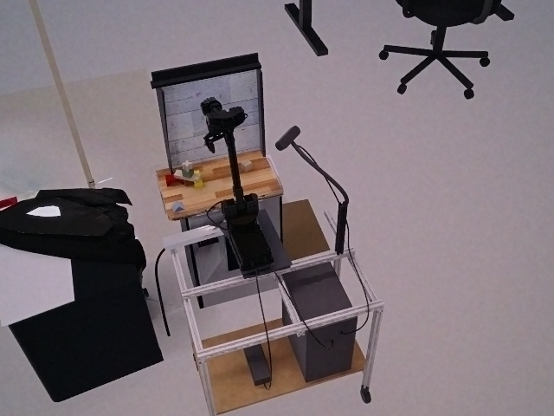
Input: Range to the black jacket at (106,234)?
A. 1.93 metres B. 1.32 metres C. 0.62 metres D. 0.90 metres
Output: A. 1.93 metres
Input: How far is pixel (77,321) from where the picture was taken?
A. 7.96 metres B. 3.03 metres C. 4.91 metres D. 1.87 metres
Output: D. 1.87 metres
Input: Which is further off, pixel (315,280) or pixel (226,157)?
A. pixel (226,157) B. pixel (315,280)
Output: A. pixel (226,157)
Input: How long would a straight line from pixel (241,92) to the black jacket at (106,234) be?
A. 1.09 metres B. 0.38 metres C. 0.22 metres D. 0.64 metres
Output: D. 0.64 metres
